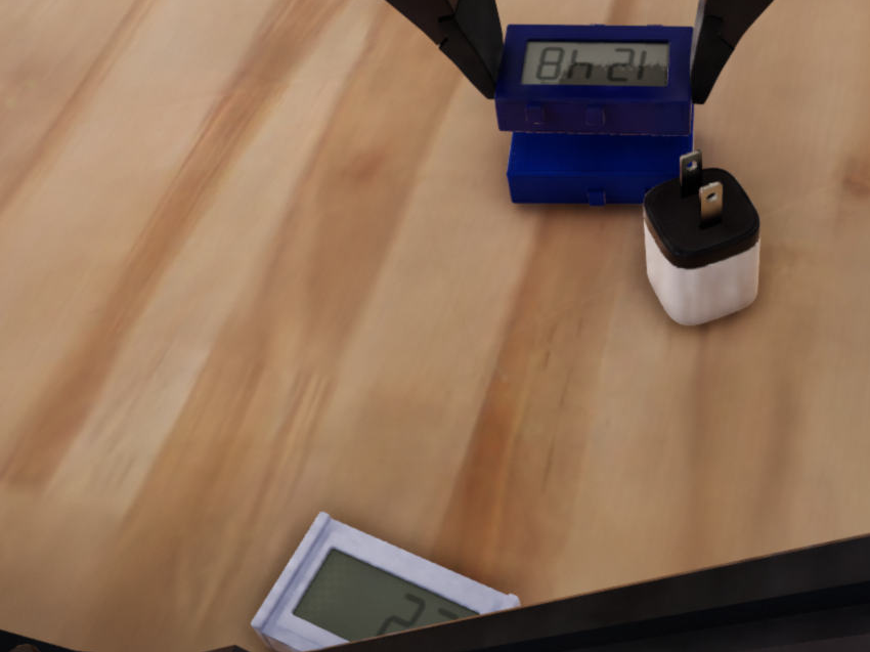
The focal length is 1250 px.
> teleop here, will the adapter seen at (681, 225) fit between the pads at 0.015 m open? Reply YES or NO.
NO
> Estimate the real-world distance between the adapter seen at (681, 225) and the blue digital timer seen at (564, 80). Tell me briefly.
Around 0.061 m.
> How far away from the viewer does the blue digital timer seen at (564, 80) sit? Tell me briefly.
It's about 0.376 m away.
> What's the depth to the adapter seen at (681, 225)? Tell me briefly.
The depth is 0.348 m.
